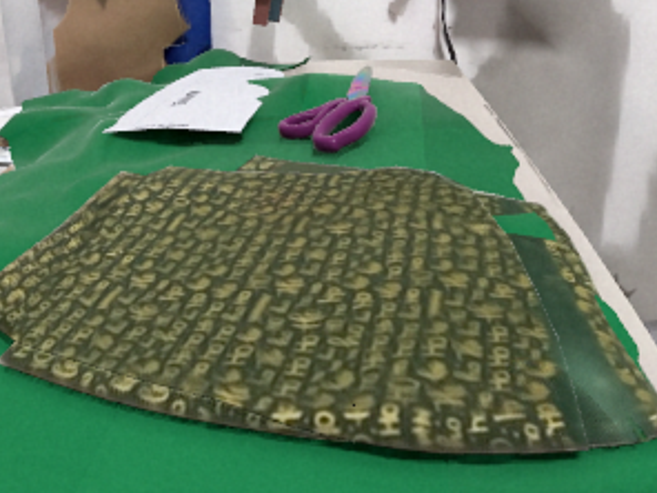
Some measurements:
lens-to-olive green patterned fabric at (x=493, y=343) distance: 19.4 centimeters.
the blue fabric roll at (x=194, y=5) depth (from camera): 82.7 centimeters.
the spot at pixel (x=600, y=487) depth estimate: 13.7 centimeters.
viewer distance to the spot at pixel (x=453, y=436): 15.6 centimeters.
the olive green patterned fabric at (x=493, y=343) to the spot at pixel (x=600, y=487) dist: 7.3 centimeters.
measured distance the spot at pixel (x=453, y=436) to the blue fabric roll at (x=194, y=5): 87.8 centimeters.
